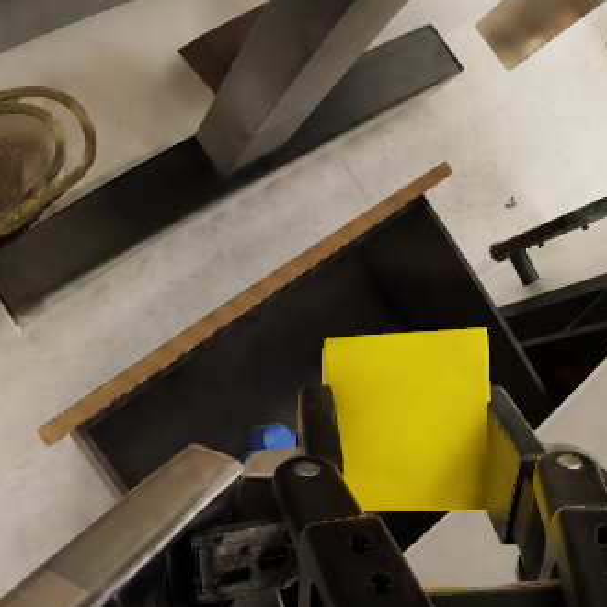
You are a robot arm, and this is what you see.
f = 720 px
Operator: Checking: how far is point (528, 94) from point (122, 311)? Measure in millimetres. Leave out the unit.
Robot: 618
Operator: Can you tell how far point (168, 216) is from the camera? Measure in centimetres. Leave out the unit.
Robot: 63.8
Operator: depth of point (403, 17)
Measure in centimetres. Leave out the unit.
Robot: 87.1
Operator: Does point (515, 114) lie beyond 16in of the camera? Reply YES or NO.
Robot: YES
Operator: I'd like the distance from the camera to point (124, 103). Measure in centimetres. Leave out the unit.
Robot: 71.3
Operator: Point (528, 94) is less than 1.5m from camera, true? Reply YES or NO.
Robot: YES
